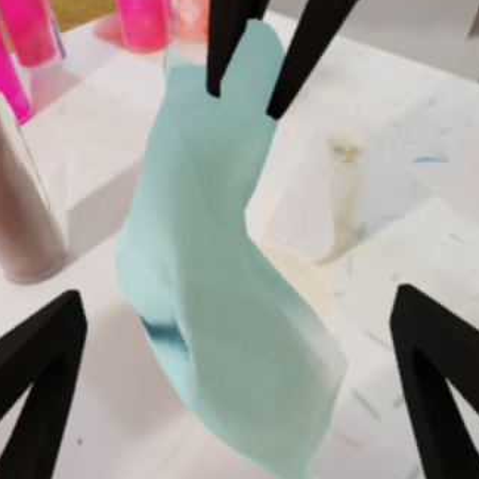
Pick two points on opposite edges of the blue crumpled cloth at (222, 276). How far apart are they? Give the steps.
True span ≈ 12.1 cm
Endpoints: (176, 51), (263, 469)
Apparent span = √((263 − 176)² + (469 − 51)²) = 427 px
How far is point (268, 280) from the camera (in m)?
0.074
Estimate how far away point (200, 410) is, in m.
0.104
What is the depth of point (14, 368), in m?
0.081
